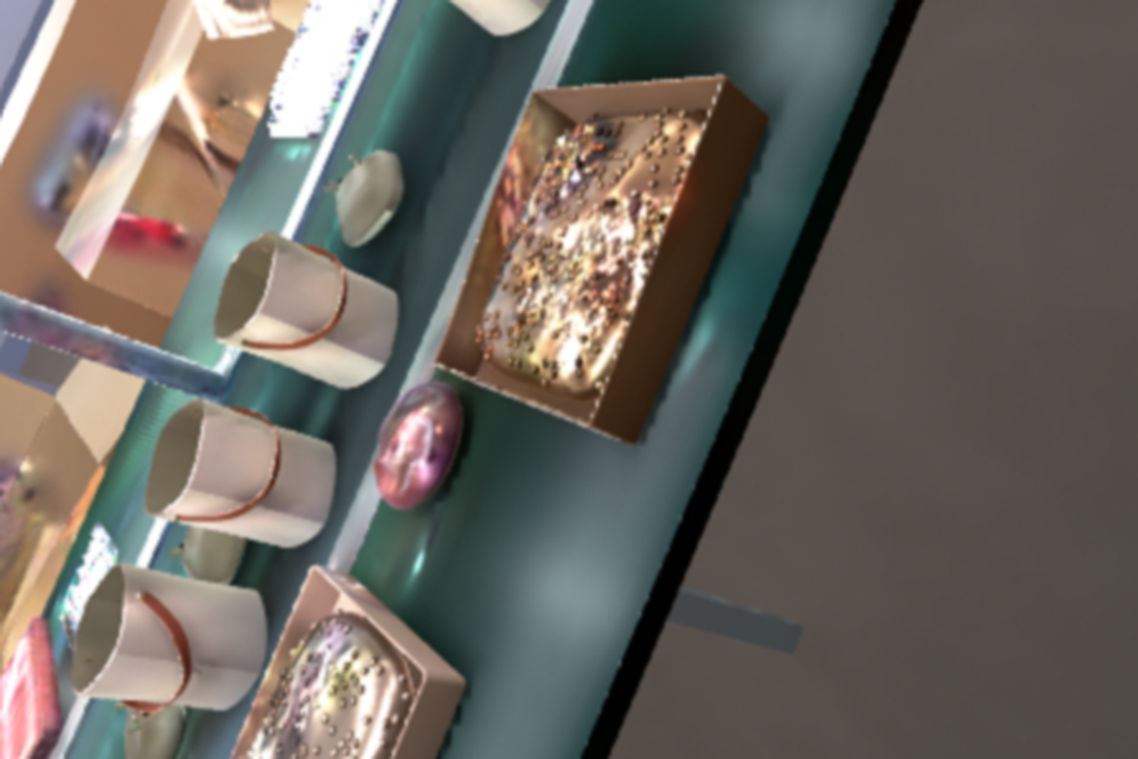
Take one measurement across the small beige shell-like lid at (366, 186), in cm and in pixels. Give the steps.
Actual span ≈ 8.6 cm
Edges: (354, 155), (381, 226)
Span in pixels = √((381 - 354)² + (226 - 155)²) = 76 px
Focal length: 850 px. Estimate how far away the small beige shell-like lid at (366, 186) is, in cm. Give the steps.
Distance from the camera = focal length · actual span / span in pixels = 850 · 8.6 / 76 = 96.2 cm
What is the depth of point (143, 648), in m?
0.730
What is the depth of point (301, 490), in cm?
79.0
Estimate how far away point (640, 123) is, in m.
0.611
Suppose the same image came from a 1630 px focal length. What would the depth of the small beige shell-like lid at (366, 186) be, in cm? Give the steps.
Distance from the camera = focal length · actual span / span in pixels = 1630 · 8.6 / 76 = 184.4 cm
